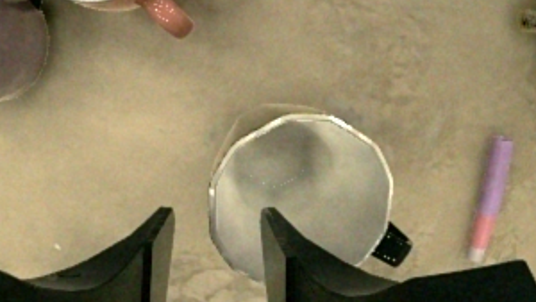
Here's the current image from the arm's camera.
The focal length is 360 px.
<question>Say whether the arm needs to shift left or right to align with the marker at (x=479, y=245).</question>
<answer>Right.</answer>
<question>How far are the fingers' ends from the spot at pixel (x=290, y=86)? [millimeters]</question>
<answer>138 millimeters.</answer>
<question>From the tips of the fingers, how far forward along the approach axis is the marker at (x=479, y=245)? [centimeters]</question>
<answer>3.3 centimeters.</answer>
